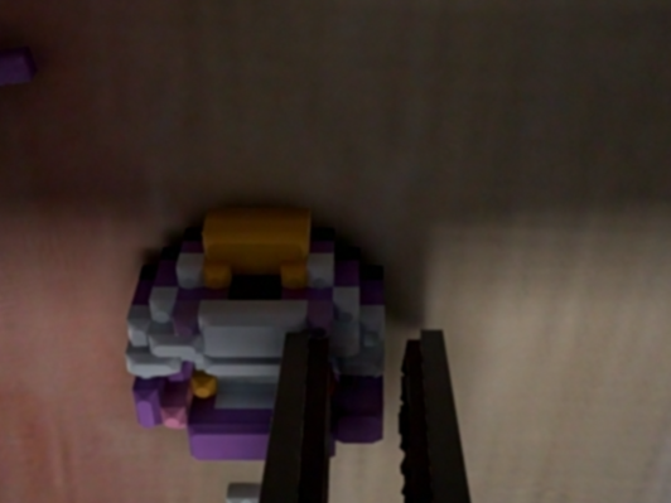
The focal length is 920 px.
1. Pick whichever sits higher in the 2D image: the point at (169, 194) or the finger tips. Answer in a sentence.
The point at (169, 194) is higher in the 2D image.
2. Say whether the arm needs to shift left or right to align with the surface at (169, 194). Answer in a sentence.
To reach the surface at (169, 194), the hand has to go left.
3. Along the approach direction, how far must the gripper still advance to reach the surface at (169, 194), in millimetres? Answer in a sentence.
The along-axis distance from the fingertips to the surface at (169, 194) works out to 17 millimetres.
